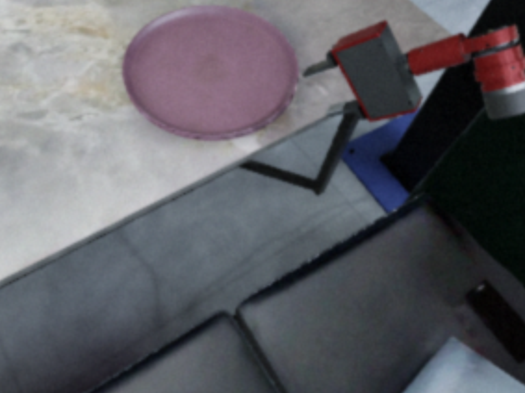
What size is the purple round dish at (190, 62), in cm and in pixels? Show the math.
Actual size ≈ 35.2 cm
Opposite edges: (122, 71), (298, 71)
Size in the image = 298 - 122 = 176 px
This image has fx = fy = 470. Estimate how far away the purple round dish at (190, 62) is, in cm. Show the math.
Depth = focal length * actual size / size in the image = 470 * 35.2 / 176 = 94.0 cm
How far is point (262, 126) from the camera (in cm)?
87.1
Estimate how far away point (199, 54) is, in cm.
97.1
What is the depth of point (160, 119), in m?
0.882
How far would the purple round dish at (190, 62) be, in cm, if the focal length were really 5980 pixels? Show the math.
Depth = focal length * actual size / size in the image = 5980 * 35.2 / 176 = 1196.0 cm
